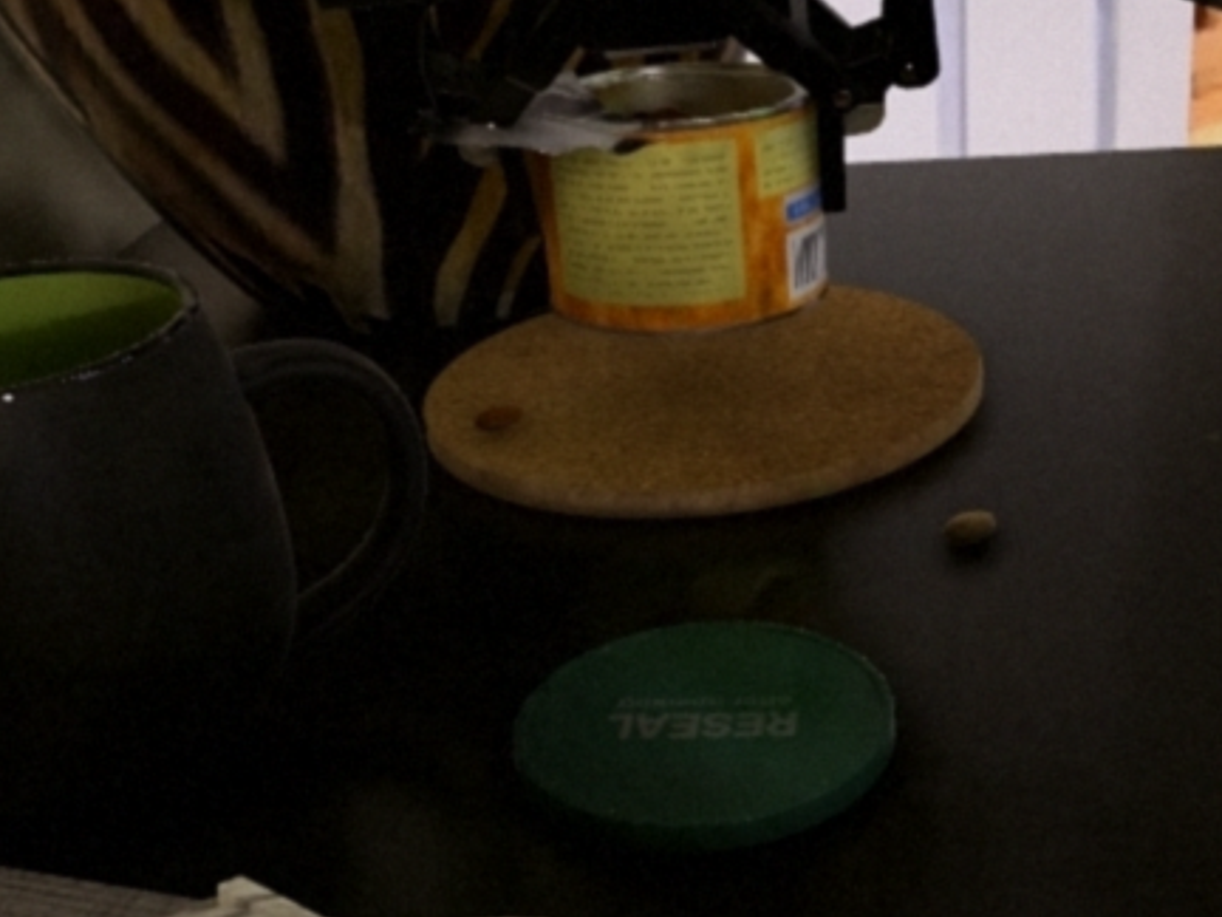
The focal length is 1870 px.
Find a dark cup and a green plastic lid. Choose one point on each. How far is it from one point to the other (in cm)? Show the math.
Dark cup: at (38, 607), depth ~ 37.1 cm
Green plastic lid: at (711, 734), depth ~ 41.9 cm
Difference in the image plane ~ 13.7 cm
Depth difference = 41.9 - 37.1 = 4.8 cm
Distance = sqrt(difference in the image plane**2 + depth difference**2) = sqrt(13.7**2 + 4.8**2) = 14.5 cm
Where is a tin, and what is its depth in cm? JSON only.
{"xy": [685, 247], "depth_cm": 51.8}
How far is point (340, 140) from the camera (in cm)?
60.2
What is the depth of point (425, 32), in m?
0.513
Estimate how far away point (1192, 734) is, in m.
0.416
